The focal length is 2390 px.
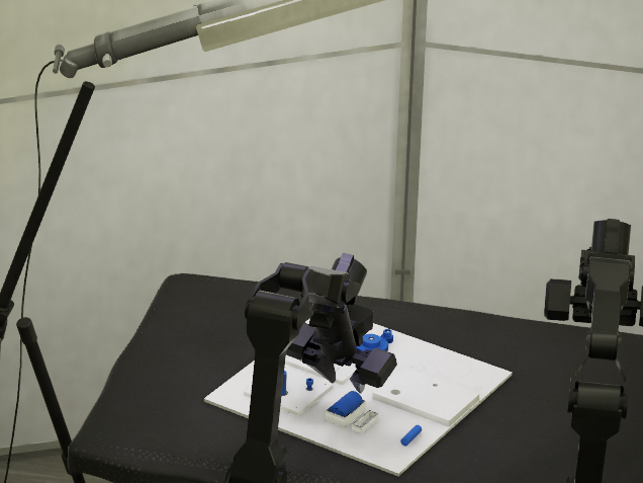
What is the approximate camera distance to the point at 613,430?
11.120ft

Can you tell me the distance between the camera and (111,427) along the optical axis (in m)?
3.948

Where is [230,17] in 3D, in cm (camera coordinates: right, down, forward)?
(-14.1, -34.5, 369.2)

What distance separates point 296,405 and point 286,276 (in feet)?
1.504

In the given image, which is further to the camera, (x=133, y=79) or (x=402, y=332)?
(x=133, y=79)

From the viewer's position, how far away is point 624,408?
3.367 m

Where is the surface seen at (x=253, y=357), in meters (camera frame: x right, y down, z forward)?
(-0.119, 0.203, 4.160)

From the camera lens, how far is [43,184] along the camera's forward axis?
3.865 metres

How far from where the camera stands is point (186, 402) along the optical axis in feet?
13.206

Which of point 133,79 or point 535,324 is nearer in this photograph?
point 535,324

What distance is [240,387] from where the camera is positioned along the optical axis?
4062 millimetres

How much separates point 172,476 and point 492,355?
0.664 metres

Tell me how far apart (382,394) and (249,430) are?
19.00 inches

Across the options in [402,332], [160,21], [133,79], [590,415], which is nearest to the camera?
[590,415]

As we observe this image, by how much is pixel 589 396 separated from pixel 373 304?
1.024 m

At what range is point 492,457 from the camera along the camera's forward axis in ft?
12.843

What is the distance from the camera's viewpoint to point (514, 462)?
390.4 centimetres
